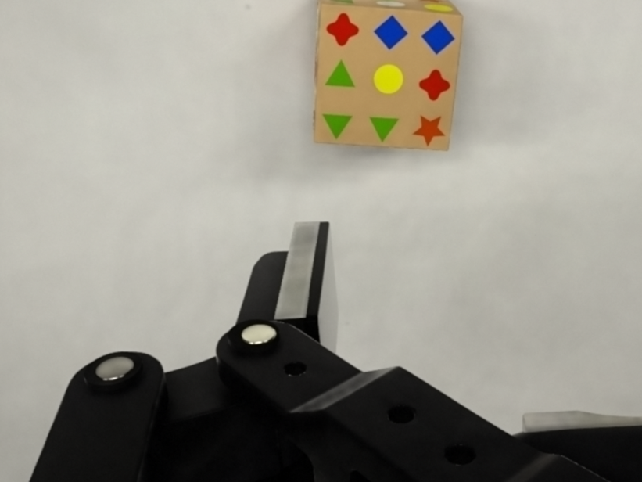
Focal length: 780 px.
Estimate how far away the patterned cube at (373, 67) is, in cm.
29.7
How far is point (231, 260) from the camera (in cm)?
37.7
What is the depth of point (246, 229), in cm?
37.2
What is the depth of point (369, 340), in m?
0.40
